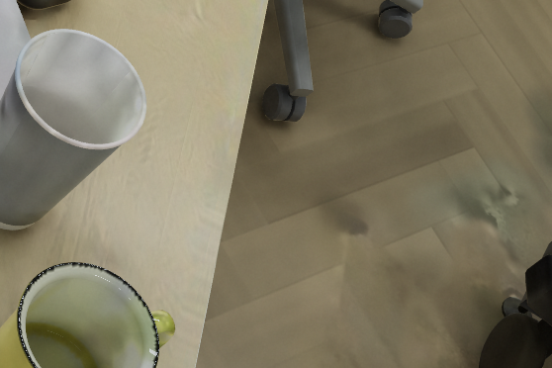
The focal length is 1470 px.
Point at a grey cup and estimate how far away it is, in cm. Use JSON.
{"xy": [43, 110], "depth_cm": 101.2}
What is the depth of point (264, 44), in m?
2.25
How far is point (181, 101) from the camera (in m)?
1.16
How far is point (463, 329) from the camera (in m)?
2.11
